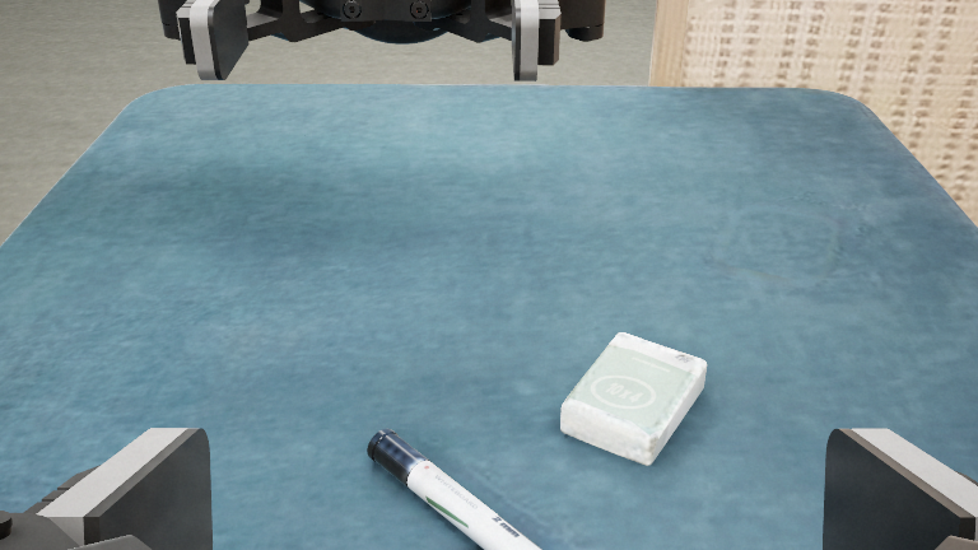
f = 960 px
Q1. What translation, sideways and vertical only, points the jaws at the surface at (563, 26)?
A1. right 20 millimetres and up 93 millimetres

Q2. Is the surface at (692, 494) on the left or right of the gripper as seen in the photo?
A2. right

Q3. my fingertips and the surface at (604, 420), less than 200 millimetres apart?
A3. nope

Q4. To get the surface at (692, 494) straight ahead of the gripper, up or down in its camera view?
A4. down

